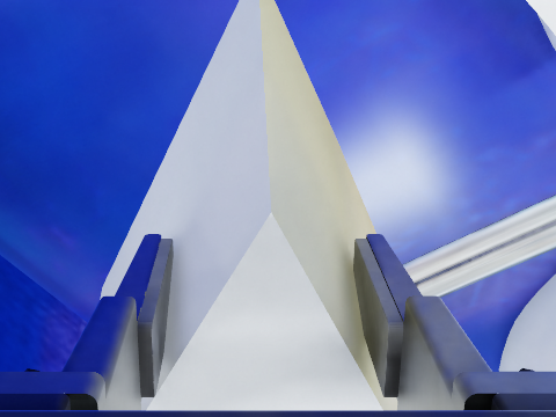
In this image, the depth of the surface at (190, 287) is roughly 168 millimetres.
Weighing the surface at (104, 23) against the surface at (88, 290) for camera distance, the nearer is the surface at (104, 23).
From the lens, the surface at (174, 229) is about 204 millimetres away.
